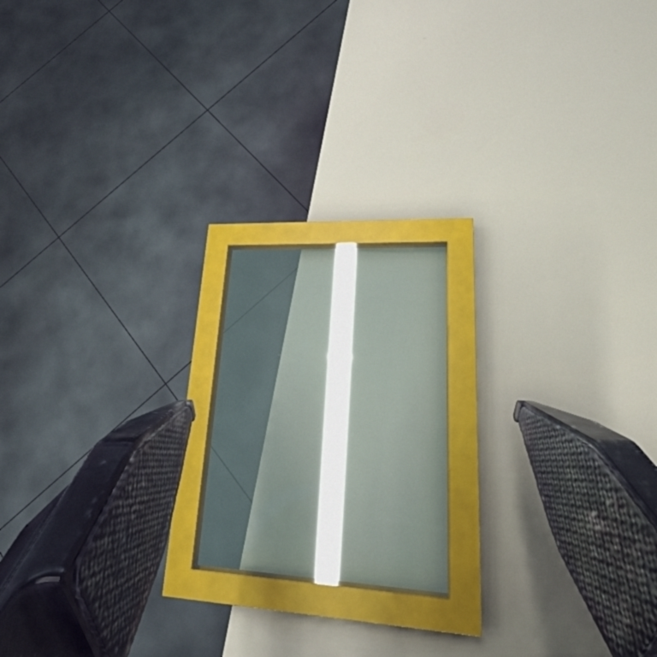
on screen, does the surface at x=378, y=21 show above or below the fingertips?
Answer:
above
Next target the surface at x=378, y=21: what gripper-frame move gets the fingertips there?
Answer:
right: 1.5 cm, up: 9.5 cm, forward: 14.3 cm
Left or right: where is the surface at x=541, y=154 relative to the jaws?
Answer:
right
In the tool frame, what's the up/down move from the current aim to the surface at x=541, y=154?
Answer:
up: 4.8 cm
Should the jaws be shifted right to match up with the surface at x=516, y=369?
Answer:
yes
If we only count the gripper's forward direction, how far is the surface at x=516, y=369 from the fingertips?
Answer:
approximately 3.7 cm
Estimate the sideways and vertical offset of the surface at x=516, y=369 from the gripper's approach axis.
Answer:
right: 5.6 cm, down: 1.3 cm
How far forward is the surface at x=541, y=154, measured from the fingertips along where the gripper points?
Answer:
approximately 8.8 cm
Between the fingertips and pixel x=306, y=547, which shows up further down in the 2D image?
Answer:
pixel x=306, y=547
